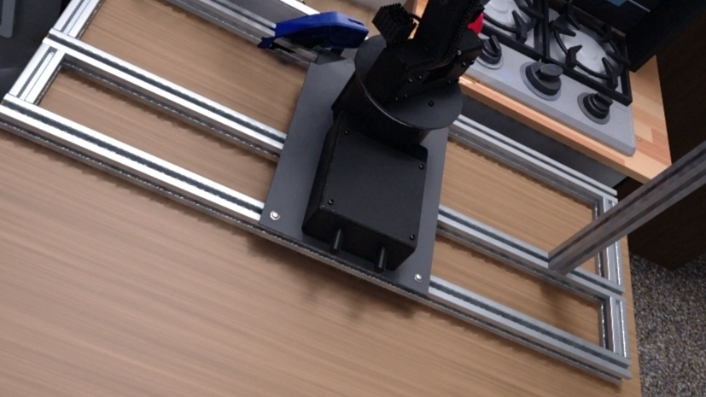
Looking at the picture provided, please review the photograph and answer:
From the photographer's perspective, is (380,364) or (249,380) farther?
(380,364)

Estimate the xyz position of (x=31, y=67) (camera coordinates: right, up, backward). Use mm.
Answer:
(-258, 106, -565)

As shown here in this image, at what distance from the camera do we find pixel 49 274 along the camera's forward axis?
50.4 cm

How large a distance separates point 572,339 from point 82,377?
43.3 centimetres

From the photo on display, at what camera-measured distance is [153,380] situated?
1.634 ft

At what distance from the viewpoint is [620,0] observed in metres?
0.99

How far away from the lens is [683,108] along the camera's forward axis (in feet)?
4.38

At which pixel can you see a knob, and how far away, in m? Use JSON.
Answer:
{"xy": [545, 84], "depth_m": 0.866}

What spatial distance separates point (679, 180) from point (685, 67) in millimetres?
777

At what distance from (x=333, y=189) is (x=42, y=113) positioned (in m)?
0.23

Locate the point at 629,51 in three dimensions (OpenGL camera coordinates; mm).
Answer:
(395, 210, -1039)

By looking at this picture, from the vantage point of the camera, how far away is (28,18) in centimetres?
87.8

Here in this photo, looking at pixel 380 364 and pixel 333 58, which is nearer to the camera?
pixel 380 364

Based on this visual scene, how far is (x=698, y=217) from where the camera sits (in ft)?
5.07

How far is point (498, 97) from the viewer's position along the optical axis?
2.796ft

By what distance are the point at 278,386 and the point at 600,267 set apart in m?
0.40

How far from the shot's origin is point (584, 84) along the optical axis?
3.037 ft

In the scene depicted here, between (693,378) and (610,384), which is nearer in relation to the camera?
(610,384)
